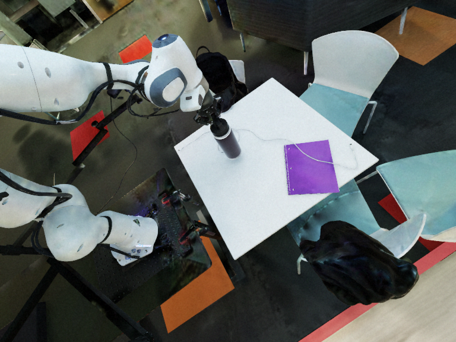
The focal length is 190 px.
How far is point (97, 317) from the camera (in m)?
0.81
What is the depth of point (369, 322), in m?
1.15
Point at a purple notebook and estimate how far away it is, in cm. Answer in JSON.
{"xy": [314, 176], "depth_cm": 86.4}
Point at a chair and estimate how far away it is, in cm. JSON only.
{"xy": [348, 59], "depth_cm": 118.4}
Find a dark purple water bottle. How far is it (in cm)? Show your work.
Pixel: (230, 151)
Endpoints: (221, 148), (236, 139)
Span in the image = sqrt((236 - 221)**2 + (148 - 139)**2) = 17 px
Real span ~ 8.2 cm
Depth = focal length * real span / span in the image = 190 * 8.2 / 17 = 91.6 cm
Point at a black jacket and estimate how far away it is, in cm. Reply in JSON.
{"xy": [347, 278], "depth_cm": 56.1}
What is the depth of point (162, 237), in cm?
84.3
